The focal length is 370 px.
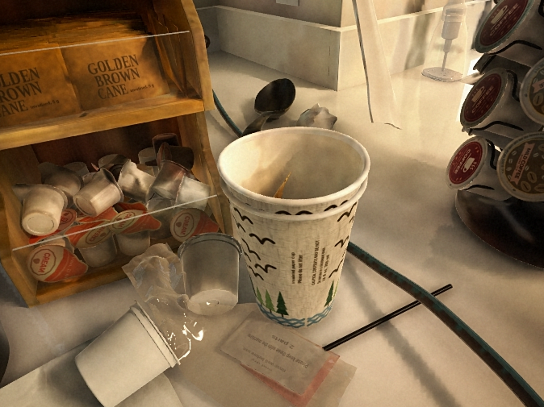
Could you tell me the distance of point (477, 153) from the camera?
0.310 m

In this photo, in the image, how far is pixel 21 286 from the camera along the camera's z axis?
27.9cm

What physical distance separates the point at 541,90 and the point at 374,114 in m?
0.240

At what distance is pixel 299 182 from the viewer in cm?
27.1

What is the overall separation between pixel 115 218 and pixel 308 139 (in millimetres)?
180

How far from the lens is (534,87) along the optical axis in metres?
0.244

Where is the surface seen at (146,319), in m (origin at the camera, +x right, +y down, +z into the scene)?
(-0.074, 0.068, 0.221)

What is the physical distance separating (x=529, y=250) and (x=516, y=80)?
0.134 meters

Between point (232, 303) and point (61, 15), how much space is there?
0.294 meters

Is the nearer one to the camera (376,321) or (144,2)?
(376,321)

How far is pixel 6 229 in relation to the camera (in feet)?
0.892

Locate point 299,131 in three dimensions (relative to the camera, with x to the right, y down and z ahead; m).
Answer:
(0.018, -0.049, 0.252)

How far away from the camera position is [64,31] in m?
0.264

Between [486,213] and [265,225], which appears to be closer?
[265,225]

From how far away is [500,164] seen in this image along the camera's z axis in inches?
11.04

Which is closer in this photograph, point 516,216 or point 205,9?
point 516,216

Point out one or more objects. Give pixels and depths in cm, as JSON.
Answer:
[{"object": "white coffee pod", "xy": [123, 353], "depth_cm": 21.2}, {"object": "patterned paper cup", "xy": [298, 245], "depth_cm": 20.5}, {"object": "cream cup", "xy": [139, 188], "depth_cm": 33.1}, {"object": "small translucent packet", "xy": [306, 381], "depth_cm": 22.9}, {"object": "long thin white strip", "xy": [378, 111], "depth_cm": 7.1}]

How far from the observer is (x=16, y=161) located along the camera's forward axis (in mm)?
330
